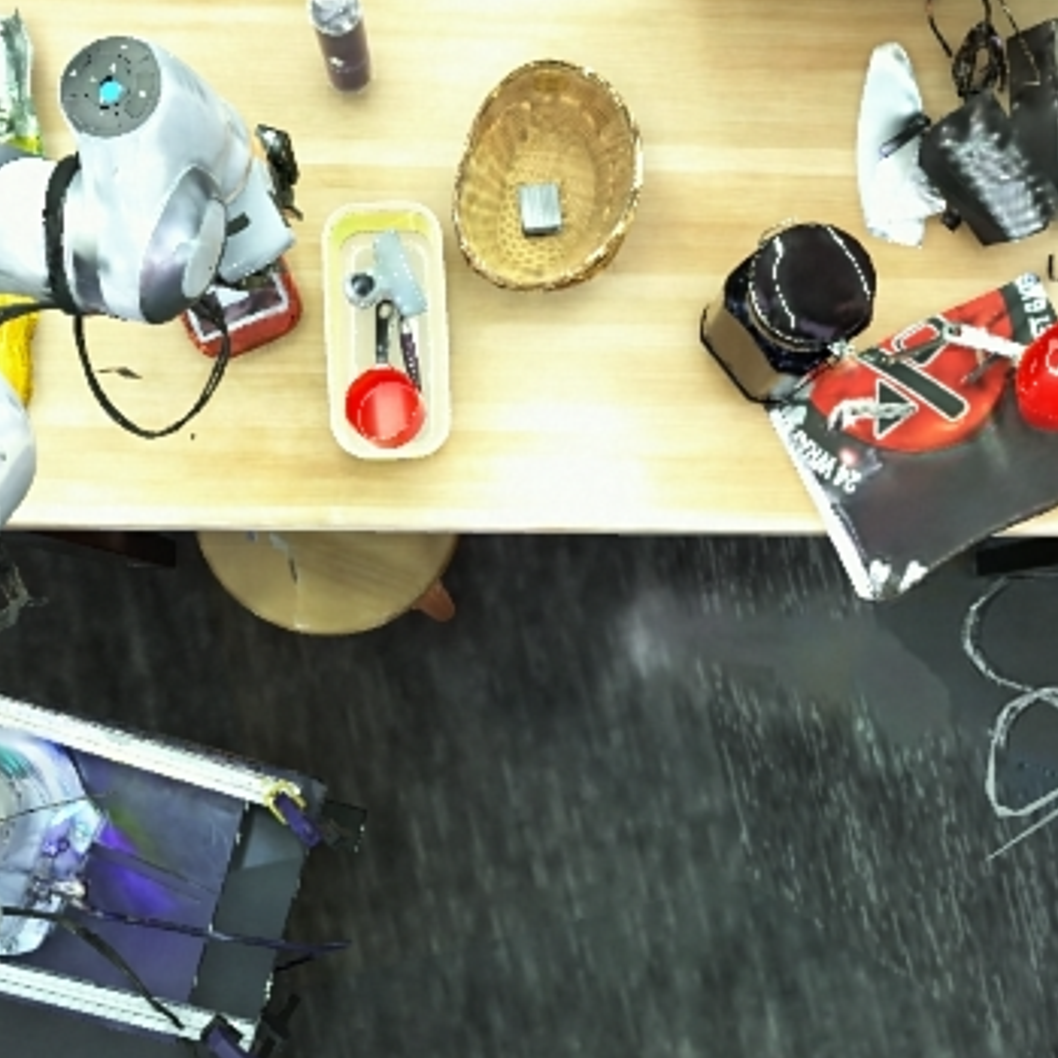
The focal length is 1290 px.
Tell me if the brown woven basket at [601, 177] is wider than 0.28 m.
Answer: No
Measure how far the brown woven basket at [601, 177] and the black power adapter at [983, 143] are from each other. I need it in m. No need to be exact.
Answer: About 0.4 m, straight-line.
